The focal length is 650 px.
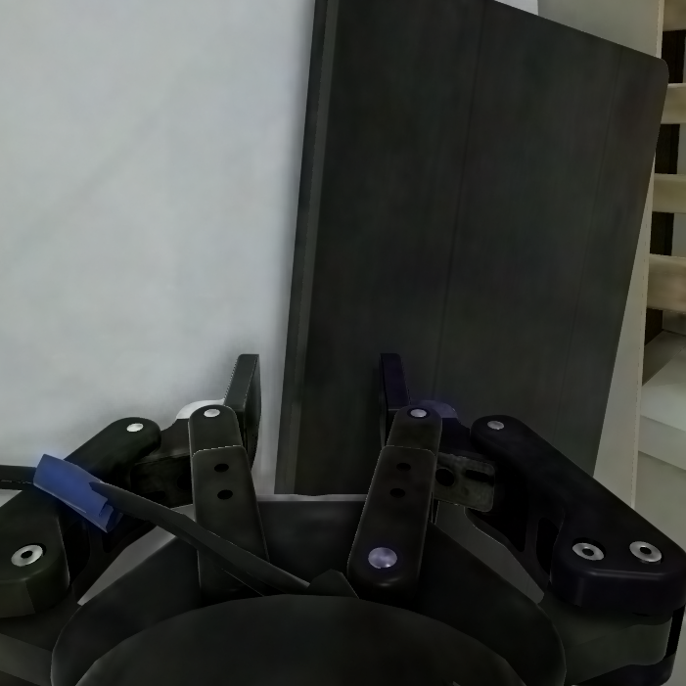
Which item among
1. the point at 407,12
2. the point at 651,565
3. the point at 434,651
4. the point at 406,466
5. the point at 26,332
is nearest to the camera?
the point at 434,651

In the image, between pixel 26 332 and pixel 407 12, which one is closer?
pixel 26 332

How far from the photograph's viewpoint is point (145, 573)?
0.399 feet

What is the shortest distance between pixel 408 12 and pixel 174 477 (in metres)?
0.15

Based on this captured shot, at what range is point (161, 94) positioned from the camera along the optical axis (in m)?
0.17

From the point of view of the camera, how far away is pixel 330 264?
204 millimetres

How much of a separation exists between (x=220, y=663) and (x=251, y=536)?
1.86 inches

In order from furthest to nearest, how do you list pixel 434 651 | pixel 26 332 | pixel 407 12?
pixel 407 12
pixel 26 332
pixel 434 651

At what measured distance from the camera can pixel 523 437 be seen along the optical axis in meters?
0.16

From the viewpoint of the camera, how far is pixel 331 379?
0.22 metres

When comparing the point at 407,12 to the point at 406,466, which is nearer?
the point at 406,466

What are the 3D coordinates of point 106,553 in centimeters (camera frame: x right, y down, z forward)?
(-5.4, 4.7, 15.4)

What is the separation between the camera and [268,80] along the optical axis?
18.8 cm

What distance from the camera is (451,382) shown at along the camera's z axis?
0.867 feet

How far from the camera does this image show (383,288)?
8.76 inches

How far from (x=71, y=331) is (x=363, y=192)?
0.10 m

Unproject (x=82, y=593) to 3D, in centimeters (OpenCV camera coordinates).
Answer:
(-5.7, 5.4, 14.8)

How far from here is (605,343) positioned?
345 mm

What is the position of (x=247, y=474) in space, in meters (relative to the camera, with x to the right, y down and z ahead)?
(-0.020, 0.027, 0.139)

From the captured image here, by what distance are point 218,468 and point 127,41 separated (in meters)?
0.11

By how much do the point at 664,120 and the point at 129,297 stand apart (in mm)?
396

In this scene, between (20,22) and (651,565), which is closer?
(651,565)

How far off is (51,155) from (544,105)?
0.614ft
